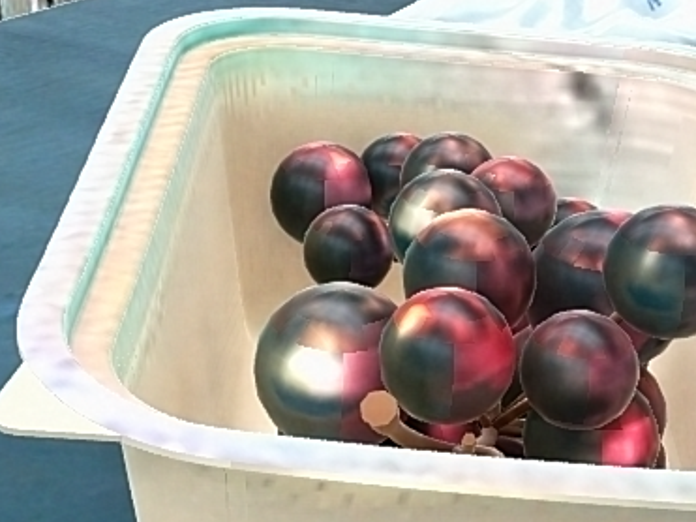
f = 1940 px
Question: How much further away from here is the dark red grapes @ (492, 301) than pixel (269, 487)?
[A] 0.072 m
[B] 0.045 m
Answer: B

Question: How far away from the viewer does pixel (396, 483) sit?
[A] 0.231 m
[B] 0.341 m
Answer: A

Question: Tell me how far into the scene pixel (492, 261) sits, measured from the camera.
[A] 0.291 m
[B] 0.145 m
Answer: A

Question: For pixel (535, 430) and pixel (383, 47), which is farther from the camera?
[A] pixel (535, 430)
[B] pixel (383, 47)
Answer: B

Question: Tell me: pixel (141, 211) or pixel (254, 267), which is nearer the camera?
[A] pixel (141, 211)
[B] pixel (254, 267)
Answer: A

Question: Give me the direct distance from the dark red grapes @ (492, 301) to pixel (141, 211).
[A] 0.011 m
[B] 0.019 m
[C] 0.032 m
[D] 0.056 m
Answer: D

